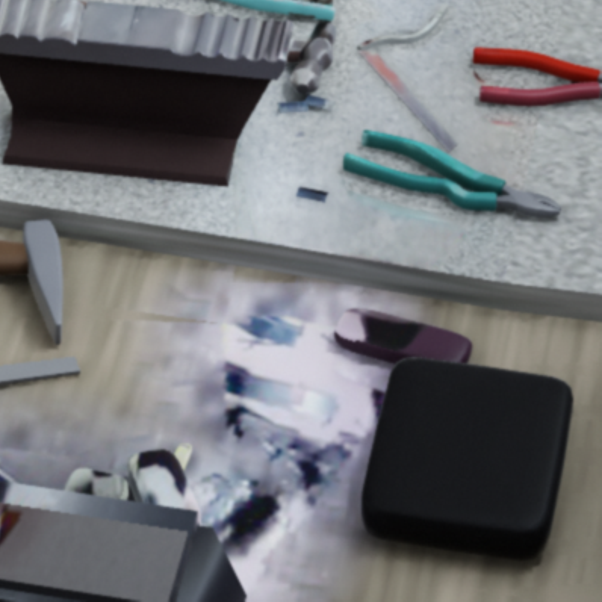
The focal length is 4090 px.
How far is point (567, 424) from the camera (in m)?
3.016
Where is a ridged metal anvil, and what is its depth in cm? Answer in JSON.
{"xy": [142, 85], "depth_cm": 325.2}
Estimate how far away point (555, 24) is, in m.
3.411
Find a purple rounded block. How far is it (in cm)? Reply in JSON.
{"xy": [351, 332], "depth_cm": 312.1}
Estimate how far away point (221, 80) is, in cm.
323.7
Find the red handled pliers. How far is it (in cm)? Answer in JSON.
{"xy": [570, 93], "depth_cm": 331.9}
